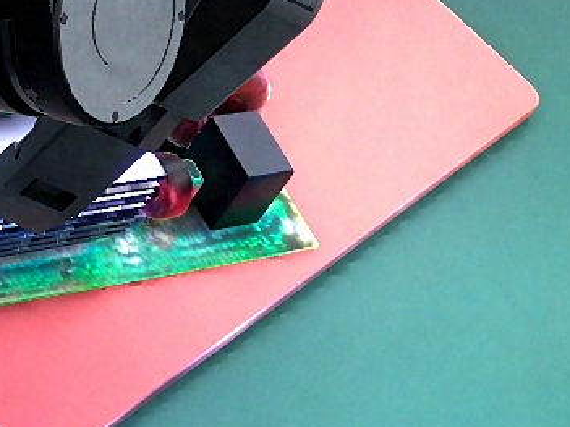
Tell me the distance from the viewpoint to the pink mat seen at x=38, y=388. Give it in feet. around 5.1 ft
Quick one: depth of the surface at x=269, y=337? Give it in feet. around 5.5 ft
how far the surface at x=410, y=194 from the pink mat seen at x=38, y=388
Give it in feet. around 1.0 ft
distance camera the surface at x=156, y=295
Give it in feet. around 5.4 ft
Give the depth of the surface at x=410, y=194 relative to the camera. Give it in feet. around 5.8 ft
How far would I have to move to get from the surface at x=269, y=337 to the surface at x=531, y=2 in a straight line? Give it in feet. around 1.2 ft
